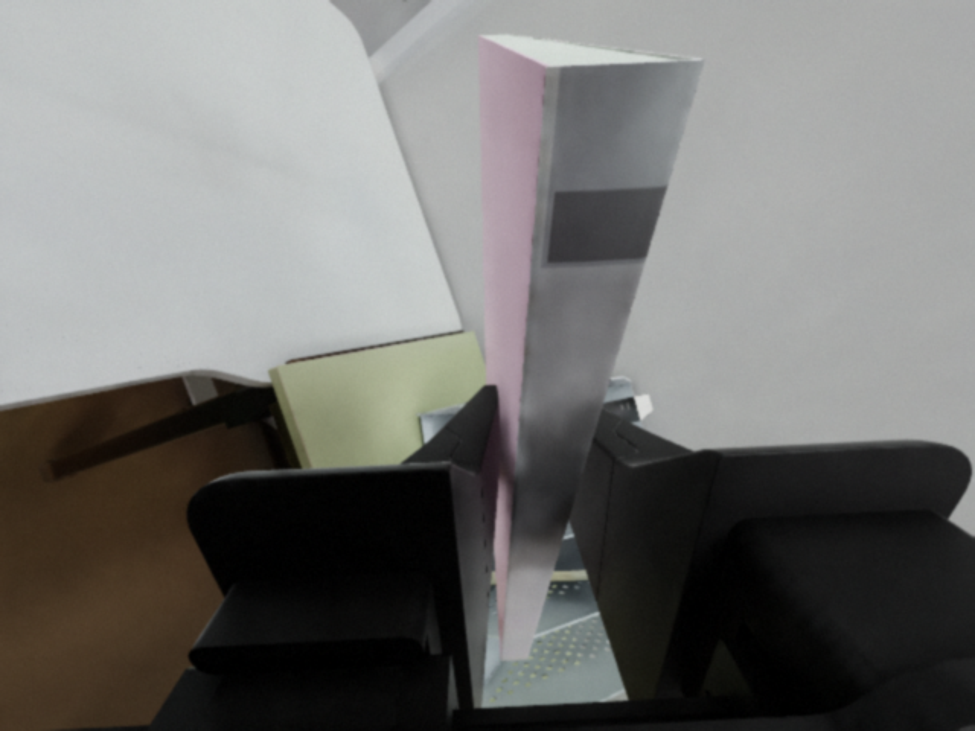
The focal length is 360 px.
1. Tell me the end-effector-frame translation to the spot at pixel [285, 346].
left: 200 millimeters; down: 66 millimeters; forward: 232 millimeters
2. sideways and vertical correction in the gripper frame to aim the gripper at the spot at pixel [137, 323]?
left: 254 millimeters; down: 18 millimeters
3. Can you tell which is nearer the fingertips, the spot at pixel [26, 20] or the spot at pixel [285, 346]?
spot at pixel [285, 346]
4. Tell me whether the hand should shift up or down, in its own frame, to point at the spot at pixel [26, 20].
up
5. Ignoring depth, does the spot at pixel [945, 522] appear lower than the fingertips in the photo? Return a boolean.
true
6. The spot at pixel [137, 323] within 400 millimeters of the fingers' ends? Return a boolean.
true
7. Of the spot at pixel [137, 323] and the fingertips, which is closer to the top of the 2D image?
the spot at pixel [137, 323]
